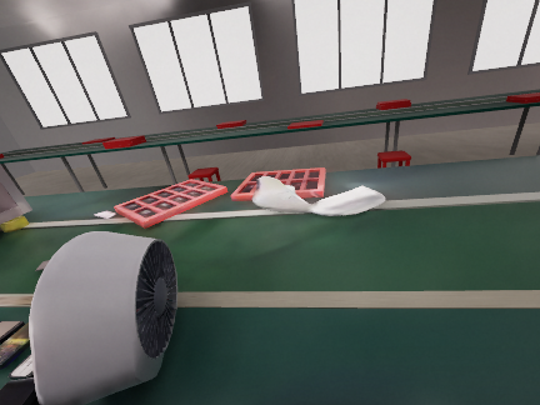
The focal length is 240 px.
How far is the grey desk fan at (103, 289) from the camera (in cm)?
32.8
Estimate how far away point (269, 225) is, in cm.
83.8
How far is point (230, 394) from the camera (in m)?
0.370
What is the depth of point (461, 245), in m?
0.624
